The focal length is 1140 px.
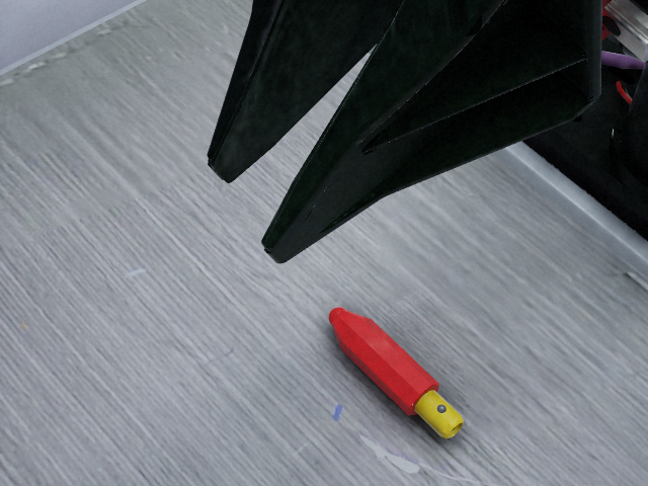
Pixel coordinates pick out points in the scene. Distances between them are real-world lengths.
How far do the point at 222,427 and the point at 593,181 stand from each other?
0.218m

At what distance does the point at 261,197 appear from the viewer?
54.4 centimetres

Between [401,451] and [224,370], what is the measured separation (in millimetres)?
83

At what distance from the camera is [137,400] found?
477 mm

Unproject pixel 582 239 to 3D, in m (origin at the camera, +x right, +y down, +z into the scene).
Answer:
(0.122, -0.002, 0.536)

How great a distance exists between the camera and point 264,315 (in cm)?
50.4

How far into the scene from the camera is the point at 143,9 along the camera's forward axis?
0.620 metres

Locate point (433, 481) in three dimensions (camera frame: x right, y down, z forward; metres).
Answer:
(0.044, 0.096, 0.459)

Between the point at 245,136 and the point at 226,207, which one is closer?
the point at 245,136

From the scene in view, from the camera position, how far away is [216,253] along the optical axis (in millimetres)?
524

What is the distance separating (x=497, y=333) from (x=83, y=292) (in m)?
0.185

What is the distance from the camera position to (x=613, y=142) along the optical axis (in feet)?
1.744

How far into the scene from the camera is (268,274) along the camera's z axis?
1.698ft

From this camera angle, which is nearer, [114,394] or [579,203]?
[114,394]

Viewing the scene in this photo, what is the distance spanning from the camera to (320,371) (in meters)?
0.488

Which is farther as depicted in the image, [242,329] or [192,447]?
[242,329]

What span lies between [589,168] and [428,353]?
0.406ft

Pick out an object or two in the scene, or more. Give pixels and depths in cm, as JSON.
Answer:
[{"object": "red tapered cylinder", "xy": [391, 357], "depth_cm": 47.3}]
